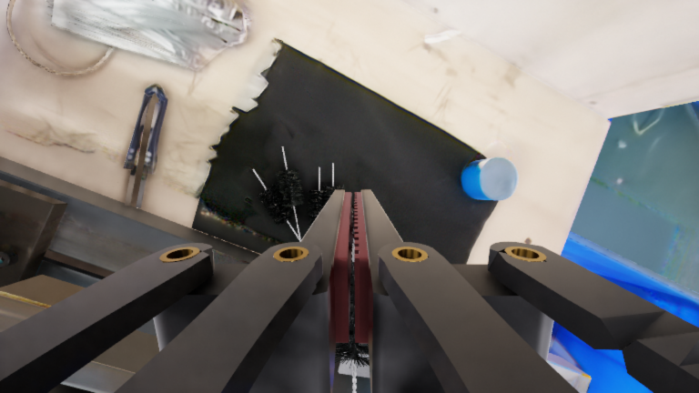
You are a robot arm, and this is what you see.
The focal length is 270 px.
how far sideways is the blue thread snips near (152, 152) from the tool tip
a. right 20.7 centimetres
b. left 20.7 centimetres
b.
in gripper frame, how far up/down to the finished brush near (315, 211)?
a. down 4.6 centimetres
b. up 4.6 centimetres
a.
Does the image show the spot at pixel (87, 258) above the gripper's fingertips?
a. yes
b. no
b.
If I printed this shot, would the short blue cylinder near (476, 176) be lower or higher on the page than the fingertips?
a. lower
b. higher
b.
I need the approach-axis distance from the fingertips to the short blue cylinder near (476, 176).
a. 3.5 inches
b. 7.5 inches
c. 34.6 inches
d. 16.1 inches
b.
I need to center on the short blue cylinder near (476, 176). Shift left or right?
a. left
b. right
b.
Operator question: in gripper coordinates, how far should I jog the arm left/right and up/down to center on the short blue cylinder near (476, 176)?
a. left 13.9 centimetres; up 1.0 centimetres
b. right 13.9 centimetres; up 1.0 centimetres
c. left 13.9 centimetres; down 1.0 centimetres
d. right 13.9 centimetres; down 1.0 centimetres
d.
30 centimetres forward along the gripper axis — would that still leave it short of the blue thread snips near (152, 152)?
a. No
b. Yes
a.
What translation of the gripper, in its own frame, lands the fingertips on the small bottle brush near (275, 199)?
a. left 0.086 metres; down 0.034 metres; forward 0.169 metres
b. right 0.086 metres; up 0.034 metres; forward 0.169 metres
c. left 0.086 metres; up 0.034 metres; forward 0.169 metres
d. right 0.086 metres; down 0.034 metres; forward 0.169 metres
a.
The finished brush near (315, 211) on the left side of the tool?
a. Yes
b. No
a.
